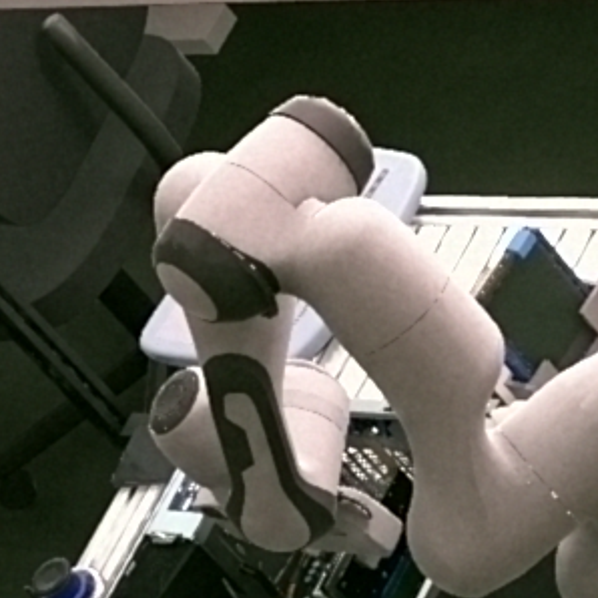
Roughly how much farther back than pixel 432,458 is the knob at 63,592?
0.84 m
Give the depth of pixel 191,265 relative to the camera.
3.81 m
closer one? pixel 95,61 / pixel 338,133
Pixel 338,133
